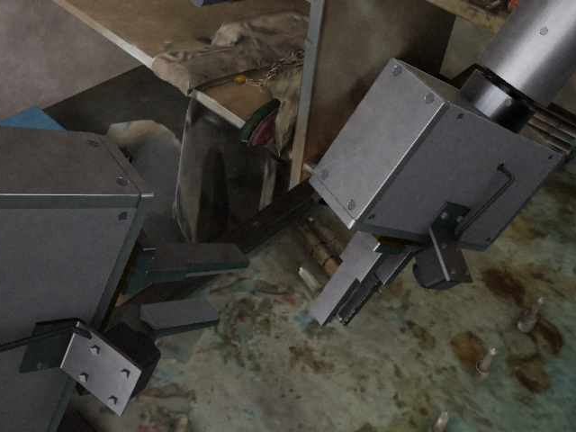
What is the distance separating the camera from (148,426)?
54.9 centimetres

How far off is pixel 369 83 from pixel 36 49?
1157 millimetres

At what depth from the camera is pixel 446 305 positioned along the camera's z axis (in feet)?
2.175

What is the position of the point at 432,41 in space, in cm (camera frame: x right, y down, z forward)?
(29.2, -35.2, 137.9)

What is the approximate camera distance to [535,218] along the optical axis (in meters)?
0.761

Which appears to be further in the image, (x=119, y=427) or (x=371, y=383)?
(x=371, y=383)

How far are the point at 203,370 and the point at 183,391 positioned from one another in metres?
0.026

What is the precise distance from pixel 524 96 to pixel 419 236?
0.098 metres

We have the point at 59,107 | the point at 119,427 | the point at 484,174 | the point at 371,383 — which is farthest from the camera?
the point at 59,107

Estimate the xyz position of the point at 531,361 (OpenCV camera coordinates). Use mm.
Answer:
(224, 134, 627)

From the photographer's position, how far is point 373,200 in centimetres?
35.4

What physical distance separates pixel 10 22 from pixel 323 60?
1154 mm

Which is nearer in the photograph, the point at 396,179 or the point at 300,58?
the point at 396,179

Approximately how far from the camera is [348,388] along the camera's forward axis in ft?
1.934

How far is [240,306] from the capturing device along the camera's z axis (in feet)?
2.098

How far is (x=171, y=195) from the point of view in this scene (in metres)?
1.909

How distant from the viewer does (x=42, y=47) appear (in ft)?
6.535
